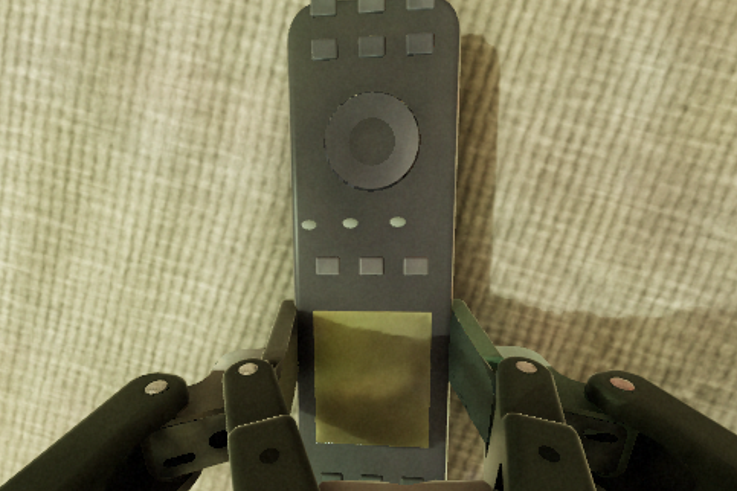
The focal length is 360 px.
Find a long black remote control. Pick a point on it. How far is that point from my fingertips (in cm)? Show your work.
Where the fingertips would meet: pixel (370, 322), depth ≈ 13.3 cm
Long black remote control: pixel (368, 261), depth ≈ 11.3 cm
Ahead = object depth - fingertip depth = 11.3 - 13.3 = -2.0 cm
Right of the fingertips ≈ -0.2 cm
Down from the fingertips ≈ -2.2 cm
Distance = sqrt(ahead^2 + right^2 + down^2) = sqrt((-2.0)^2 + (-0.2)^2 + (-2.2)^2) = 3.0 cm
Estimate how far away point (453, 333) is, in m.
0.112
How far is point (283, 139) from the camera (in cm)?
13.8
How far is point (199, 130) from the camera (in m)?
0.140
